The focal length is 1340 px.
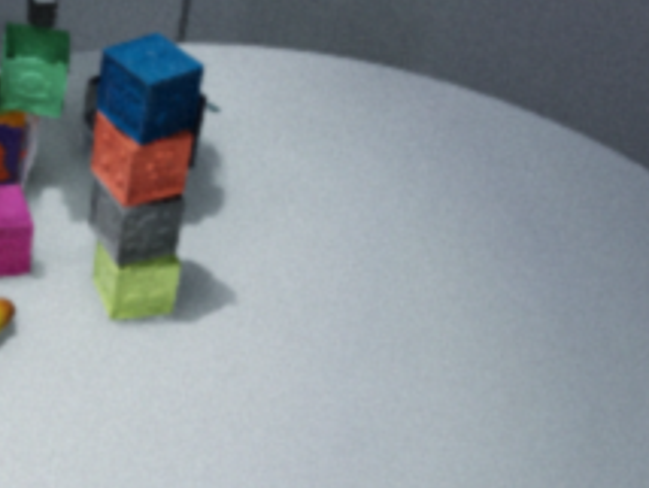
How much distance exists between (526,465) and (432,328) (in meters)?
0.158

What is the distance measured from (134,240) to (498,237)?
1.273 ft

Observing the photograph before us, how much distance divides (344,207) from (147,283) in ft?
0.860

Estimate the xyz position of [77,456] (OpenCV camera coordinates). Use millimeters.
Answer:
(-178, 153, 945)

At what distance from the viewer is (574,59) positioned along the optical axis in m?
1.998

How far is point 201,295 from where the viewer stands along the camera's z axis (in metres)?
1.114

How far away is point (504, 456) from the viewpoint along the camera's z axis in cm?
104.2

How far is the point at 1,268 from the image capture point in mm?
1076

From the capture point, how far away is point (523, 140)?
1.411m

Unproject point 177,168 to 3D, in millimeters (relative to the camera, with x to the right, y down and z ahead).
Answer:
(-112, -57, 1020)

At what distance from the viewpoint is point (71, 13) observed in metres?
2.201

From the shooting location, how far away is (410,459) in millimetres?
1017

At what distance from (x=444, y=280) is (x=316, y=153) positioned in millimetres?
202

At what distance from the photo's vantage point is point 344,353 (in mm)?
1096
